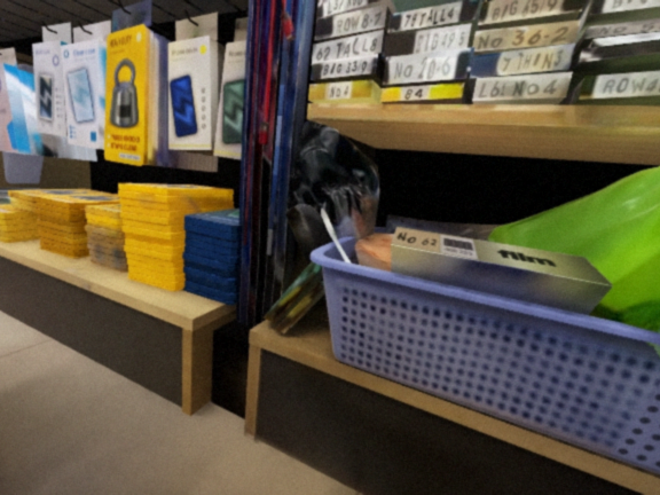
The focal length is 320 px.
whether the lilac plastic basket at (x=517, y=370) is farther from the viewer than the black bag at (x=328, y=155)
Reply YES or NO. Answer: NO
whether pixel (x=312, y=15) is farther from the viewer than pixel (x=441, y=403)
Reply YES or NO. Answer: YES
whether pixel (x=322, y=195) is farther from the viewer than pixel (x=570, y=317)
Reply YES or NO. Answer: YES
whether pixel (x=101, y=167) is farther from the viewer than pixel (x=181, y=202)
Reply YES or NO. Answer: YES
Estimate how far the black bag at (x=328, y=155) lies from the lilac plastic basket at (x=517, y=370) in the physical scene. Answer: 12.0 in
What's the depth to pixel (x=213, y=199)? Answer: 22.2 in
